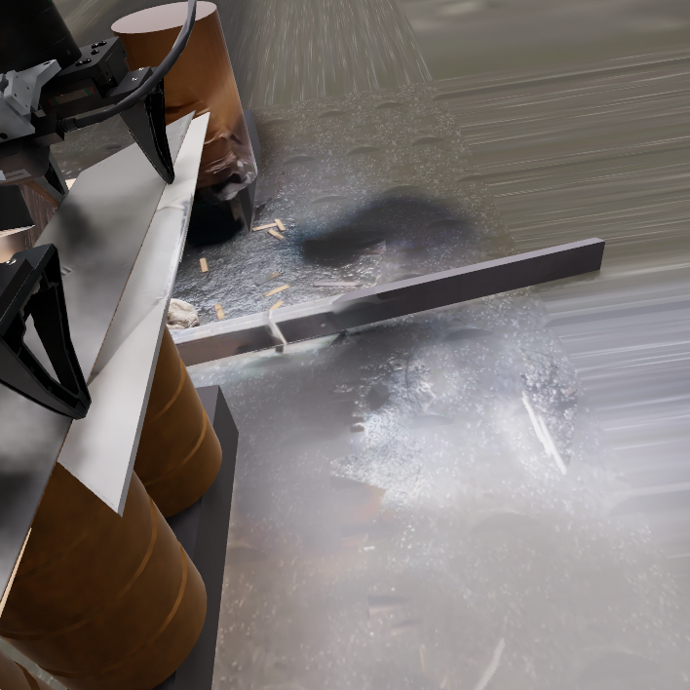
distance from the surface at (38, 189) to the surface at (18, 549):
33.5 centimeters
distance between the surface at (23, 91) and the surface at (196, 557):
57.4 centimeters
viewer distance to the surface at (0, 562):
24.3 centimeters
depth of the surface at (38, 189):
48.7 centimeters
